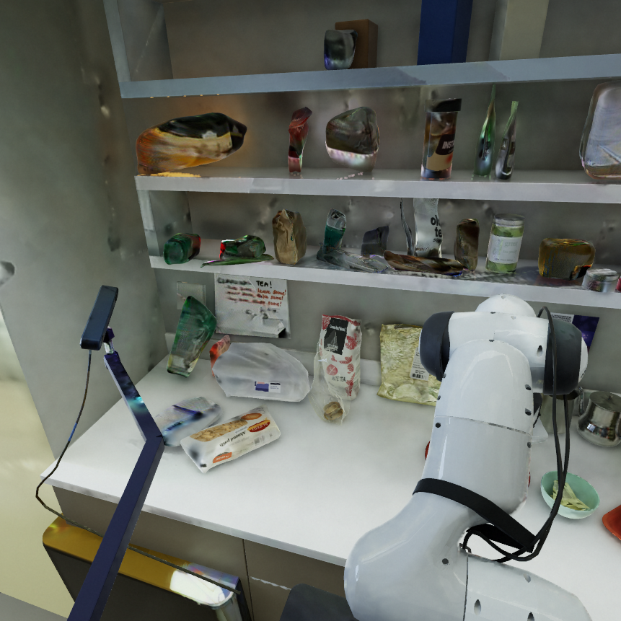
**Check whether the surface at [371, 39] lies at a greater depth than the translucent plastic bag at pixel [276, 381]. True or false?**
False.

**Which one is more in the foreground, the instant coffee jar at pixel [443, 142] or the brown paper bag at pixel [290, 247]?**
The instant coffee jar.

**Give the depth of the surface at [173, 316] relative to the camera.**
167 centimetres.

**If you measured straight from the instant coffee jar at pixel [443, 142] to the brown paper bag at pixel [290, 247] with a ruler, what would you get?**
46 centimetres.

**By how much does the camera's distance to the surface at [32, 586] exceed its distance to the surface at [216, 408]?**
26 centimetres.

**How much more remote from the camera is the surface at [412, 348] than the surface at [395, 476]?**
24 centimetres.

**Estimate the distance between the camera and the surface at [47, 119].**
109 centimetres.

